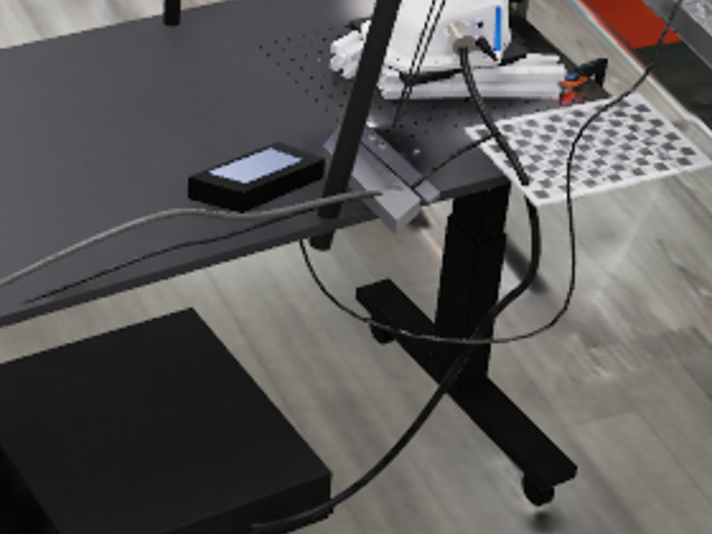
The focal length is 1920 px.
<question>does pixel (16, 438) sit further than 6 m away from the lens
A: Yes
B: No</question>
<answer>B</answer>
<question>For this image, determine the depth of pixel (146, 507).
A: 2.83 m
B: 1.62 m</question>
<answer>A</answer>
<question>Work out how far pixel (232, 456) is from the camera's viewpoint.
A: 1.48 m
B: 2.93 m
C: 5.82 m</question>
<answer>B</answer>
